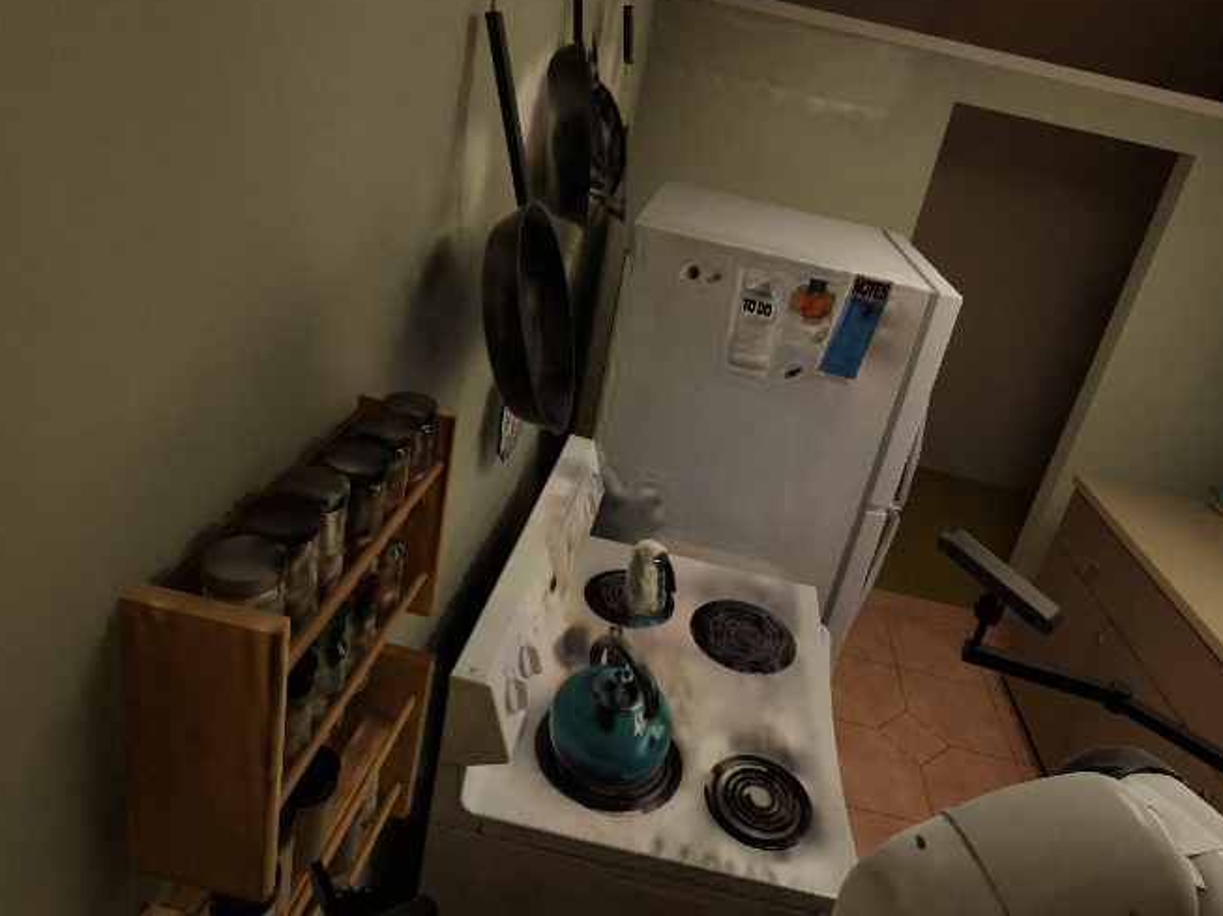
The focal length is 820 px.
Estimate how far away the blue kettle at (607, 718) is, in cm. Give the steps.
Physical size ≈ 19.7 cm
Edge pixels: (577, 670), (646, 779)
Size in pixels = sqrt((646 - 577)^2 + (779 - 670)^2) = 129 px
Distance = focal length * physical size / size in pixels = 820 * 19.7 / 129 = 125.2 cm
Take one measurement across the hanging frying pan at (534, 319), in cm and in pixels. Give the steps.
Physical size ≈ 42.6 cm
Edge pixels: (493, 11), (539, 427)
Size in pixels = sqrt((539 - 493)^2 + (427 - 11)^2) = 419 px
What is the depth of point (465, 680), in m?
1.094
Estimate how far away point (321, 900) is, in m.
0.602
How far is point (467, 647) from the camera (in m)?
1.147
